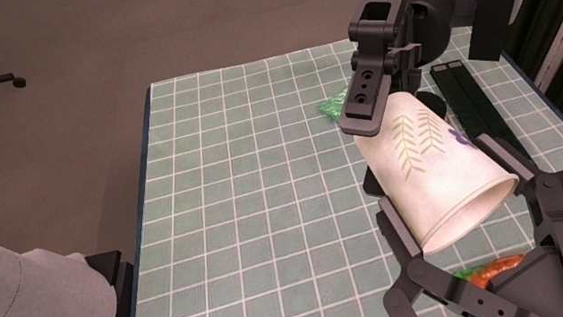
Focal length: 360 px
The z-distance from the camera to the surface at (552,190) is 17.0 centimeters.
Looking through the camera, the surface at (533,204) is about 18.7 centimeters away.
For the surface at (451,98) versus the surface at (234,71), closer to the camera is the surface at (451,98).
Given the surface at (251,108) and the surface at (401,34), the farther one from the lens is the surface at (251,108).
